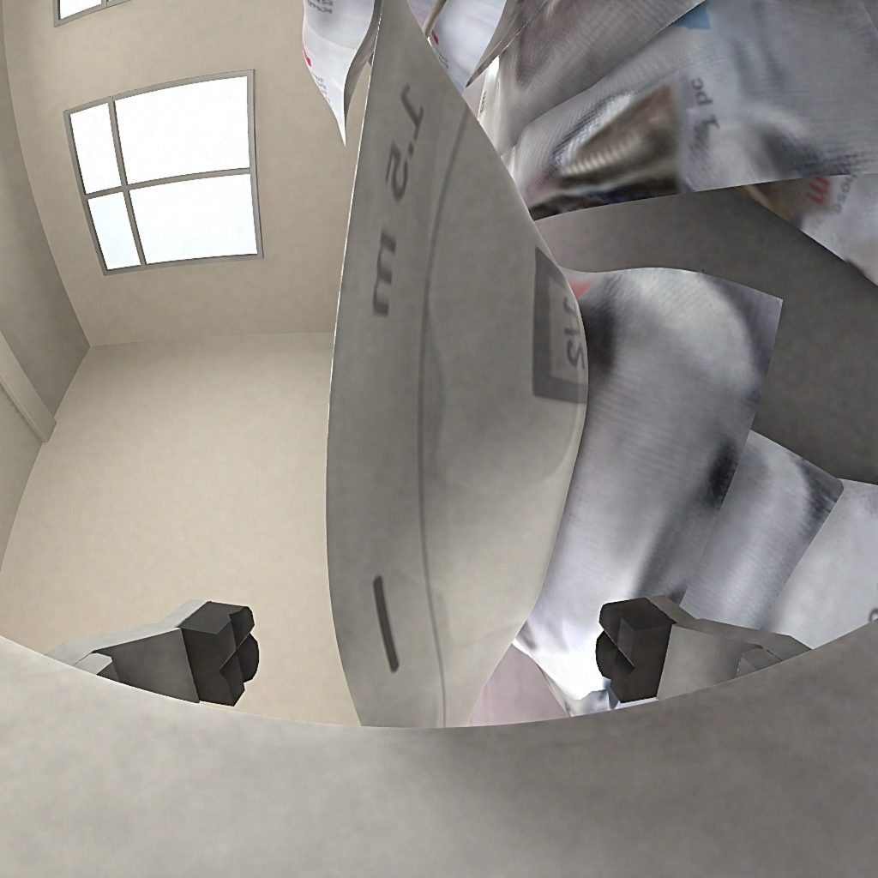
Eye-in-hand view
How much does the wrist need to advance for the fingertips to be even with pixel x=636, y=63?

approx. 0.2 inches

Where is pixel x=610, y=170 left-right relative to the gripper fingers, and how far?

right 2.4 inches

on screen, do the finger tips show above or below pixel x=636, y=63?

below

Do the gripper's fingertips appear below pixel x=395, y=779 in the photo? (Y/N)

N

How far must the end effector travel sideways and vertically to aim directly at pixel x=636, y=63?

right 2.5 inches, then up 6.3 inches

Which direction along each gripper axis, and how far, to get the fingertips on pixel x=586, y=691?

right 2.2 inches, then down 1.9 inches, then forward 1.5 inches

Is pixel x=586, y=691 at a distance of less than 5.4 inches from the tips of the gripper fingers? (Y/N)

Y

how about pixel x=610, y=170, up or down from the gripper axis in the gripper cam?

up

